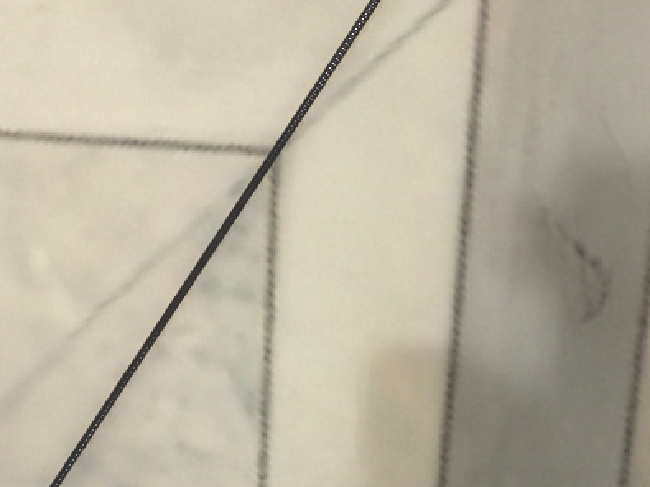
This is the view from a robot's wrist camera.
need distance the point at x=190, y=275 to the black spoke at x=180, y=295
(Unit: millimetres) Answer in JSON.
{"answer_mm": 7}
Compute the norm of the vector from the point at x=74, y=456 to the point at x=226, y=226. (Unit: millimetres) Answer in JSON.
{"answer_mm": 87}
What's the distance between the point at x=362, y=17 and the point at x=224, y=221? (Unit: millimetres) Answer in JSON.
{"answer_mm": 70}
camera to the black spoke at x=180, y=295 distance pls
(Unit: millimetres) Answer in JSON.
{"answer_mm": 264}
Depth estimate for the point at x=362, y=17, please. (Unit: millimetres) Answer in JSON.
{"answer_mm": 245}
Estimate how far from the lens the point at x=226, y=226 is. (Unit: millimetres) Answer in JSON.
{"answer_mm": 259}
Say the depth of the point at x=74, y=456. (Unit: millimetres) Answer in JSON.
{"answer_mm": 275}
